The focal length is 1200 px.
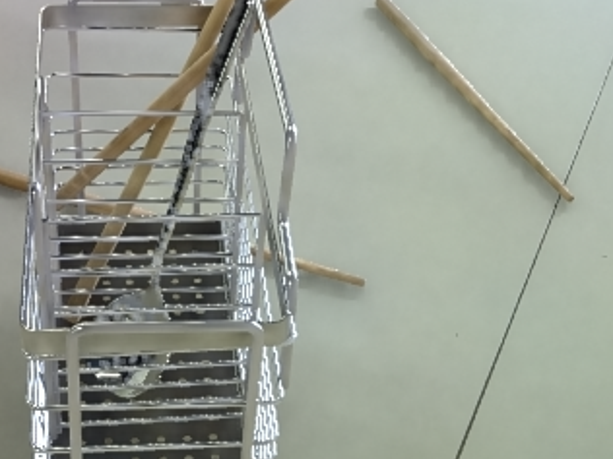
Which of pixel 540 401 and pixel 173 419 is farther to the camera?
pixel 540 401

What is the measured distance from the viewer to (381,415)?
21.23 inches

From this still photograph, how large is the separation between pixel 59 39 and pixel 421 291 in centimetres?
31.0

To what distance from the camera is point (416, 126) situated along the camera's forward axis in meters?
0.726

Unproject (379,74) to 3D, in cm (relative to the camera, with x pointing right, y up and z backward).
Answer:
(4.7, 9.9, -77.0)

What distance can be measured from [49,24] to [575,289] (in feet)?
0.971

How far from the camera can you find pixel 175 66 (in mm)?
755

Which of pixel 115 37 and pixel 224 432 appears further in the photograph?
pixel 115 37

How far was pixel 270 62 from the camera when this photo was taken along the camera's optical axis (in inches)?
16.28

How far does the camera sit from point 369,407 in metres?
0.542

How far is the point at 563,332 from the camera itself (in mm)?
594

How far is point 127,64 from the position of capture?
2.468 ft

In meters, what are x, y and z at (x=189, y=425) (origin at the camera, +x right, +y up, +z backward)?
(-0.048, -0.081, -0.494)

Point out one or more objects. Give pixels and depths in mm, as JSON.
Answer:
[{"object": "wooden chopstick", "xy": [499, 126], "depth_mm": 724}, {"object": "metal utensil", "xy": [237, 22], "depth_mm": 447}]

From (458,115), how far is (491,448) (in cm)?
26.9

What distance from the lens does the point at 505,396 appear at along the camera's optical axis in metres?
0.556

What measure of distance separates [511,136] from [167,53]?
0.224m
